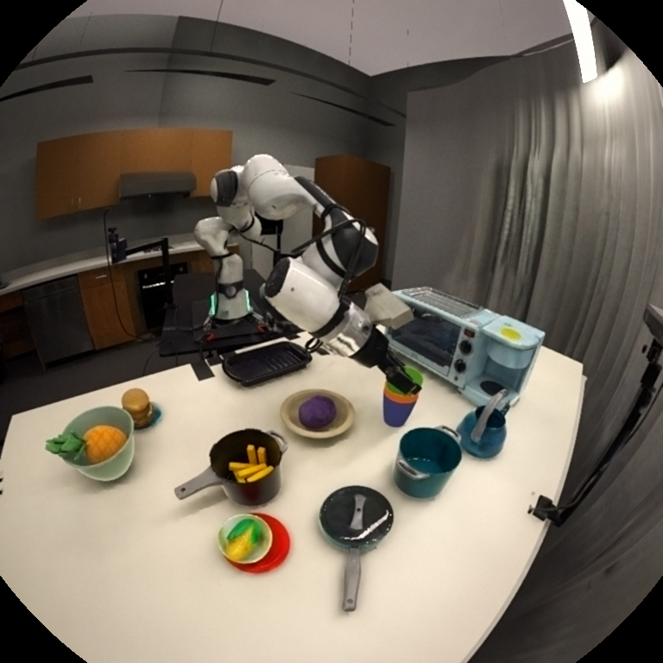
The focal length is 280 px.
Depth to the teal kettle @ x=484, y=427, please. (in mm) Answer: The distance from the camera to the teal kettle @ x=484, y=427 is 479 mm.
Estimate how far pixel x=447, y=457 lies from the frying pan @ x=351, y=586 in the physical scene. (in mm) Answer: The direct distance between the frying pan @ x=351, y=586 and pixel x=447, y=457 works out to 295 mm.
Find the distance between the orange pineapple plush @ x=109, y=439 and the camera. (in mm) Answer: The z-distance from the camera to the orange pineapple plush @ x=109, y=439 is 372 mm.
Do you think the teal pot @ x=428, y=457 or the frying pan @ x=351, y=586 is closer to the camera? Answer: Of the teal pot @ x=428, y=457 and the frying pan @ x=351, y=586, nearest the camera position is the frying pan.
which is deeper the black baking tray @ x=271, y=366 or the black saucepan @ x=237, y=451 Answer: Between the black baking tray @ x=271, y=366 and the black saucepan @ x=237, y=451, the one lying at greater depth is the black baking tray.
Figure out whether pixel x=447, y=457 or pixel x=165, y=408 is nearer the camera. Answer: Comparing pixel x=165, y=408 with pixel x=447, y=457, the nearer to the camera is pixel x=447, y=457.
